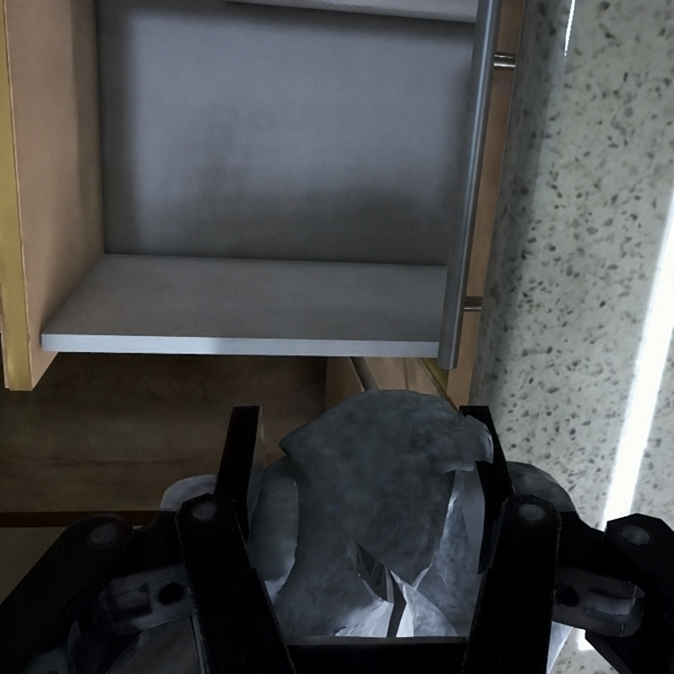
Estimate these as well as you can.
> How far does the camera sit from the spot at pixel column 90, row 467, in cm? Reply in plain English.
Relative to the camera, the spot at pixel column 90, row 467 sits at a depth of 125.1 centimetres.
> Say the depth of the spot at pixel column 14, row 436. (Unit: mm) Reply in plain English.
From the viewpoint of this photo, the spot at pixel column 14, row 436 is 1215 millimetres away.
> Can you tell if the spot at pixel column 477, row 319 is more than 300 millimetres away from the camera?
yes
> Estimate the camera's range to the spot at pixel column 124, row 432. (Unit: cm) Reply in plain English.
Measured from the camera, the spot at pixel column 124, row 432 is 123.7 centimetres away.
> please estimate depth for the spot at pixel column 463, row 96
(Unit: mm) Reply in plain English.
The spot at pixel column 463, row 96 is at a depth of 696 millimetres.
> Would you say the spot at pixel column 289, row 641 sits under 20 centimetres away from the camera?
yes
